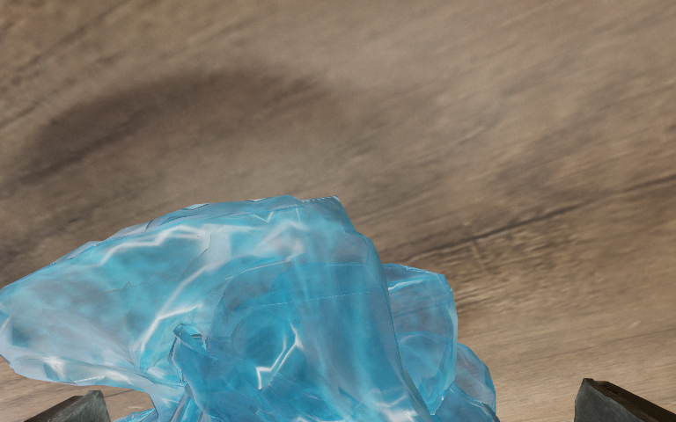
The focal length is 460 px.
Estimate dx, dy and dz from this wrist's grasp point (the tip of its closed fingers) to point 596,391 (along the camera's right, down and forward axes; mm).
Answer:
(46, -7, -8)

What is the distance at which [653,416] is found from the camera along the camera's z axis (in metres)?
0.073

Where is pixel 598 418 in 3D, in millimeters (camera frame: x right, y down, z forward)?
(48, 38, 84)

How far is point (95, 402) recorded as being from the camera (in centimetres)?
8.6

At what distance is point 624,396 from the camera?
3.18 inches

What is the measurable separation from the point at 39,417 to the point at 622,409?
98 mm

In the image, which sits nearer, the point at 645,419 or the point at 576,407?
the point at 645,419

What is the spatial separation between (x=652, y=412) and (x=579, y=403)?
18mm

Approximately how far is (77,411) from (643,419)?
0.094 m

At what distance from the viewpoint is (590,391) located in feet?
0.284

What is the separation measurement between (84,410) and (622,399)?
95 mm

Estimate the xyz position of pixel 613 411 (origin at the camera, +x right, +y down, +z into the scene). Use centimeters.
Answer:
(4.8, 3.5, 8.0)

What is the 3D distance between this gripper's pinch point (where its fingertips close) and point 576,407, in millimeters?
47

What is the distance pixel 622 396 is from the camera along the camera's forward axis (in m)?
0.081

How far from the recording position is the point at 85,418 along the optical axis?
8.3 cm

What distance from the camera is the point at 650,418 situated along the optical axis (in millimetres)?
72

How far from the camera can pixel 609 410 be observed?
0.081 metres

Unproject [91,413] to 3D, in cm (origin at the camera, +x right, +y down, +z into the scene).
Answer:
(-4.6, 3.7, 8.4)

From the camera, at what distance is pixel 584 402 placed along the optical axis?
0.089 m

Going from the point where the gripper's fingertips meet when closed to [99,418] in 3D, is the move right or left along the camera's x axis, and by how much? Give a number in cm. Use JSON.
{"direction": "left", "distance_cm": 4.7}
